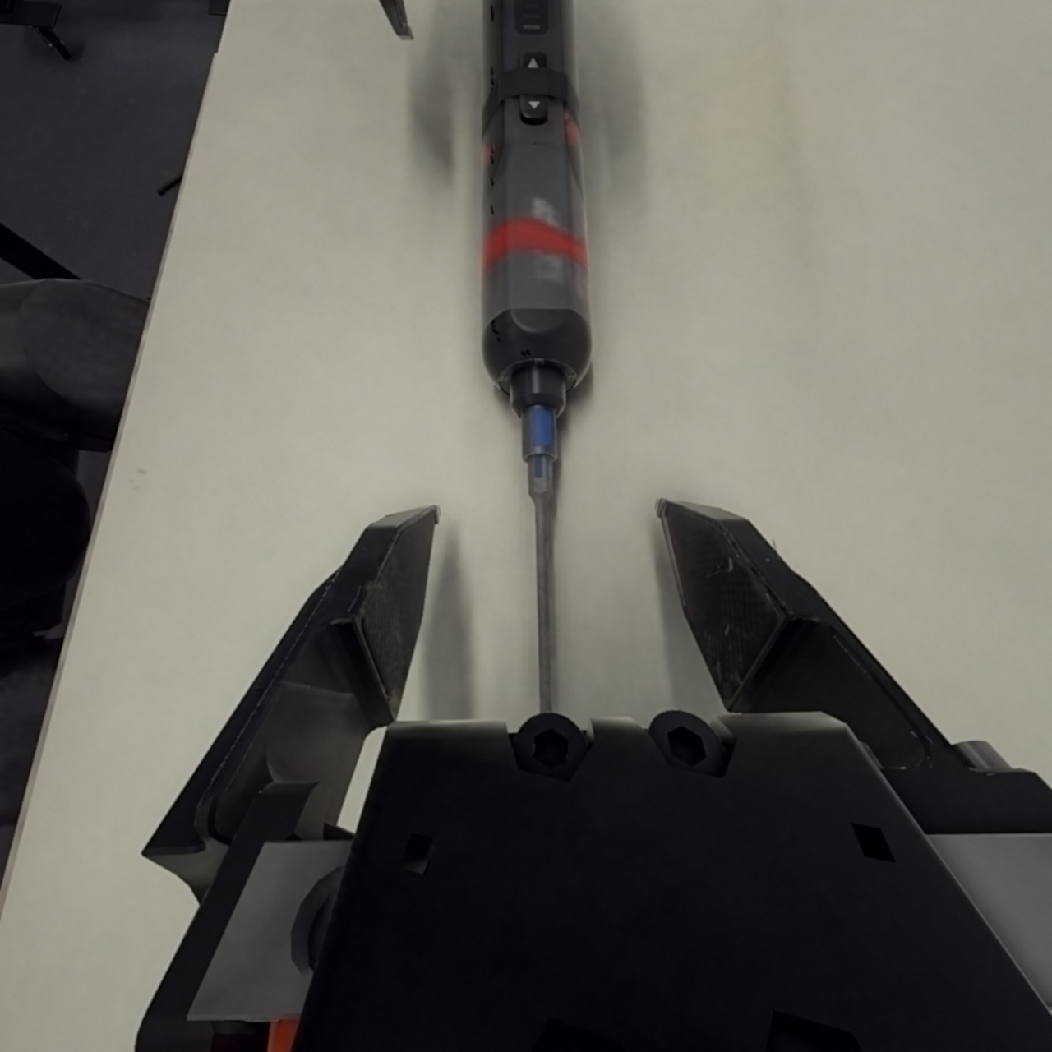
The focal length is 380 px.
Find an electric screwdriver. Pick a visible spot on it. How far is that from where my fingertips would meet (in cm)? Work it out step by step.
Where the fingertips would meet: at (547, 508), depth: about 10.7 cm
Electric screwdriver: at (532, 164), depth: about 10.8 cm
Ahead = object depth - fingertip depth = 10.8 - 10.7 = 0.1 cm
Right of the fingertips: about -0.4 cm
Down from the fingertips: about -9.9 cm
Distance = sqrt(ahead^2 + right^2 + down^2) = sqrt(0.1^2 + (-0.4)^2 + (-9.9)^2) = 9.9 cm
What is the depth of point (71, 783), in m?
0.110
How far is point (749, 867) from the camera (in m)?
0.021
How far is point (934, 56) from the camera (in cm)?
15.8
